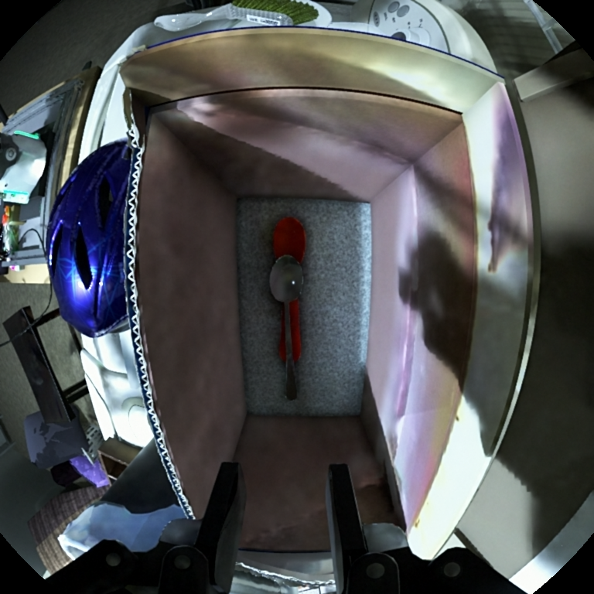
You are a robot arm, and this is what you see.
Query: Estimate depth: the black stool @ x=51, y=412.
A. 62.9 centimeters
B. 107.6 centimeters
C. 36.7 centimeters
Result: A.
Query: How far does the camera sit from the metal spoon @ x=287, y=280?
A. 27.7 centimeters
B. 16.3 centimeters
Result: A.
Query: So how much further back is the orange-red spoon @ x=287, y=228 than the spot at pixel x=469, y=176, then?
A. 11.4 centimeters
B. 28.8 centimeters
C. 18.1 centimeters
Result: C.
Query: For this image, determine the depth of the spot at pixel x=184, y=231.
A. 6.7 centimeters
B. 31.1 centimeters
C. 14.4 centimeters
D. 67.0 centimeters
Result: C.
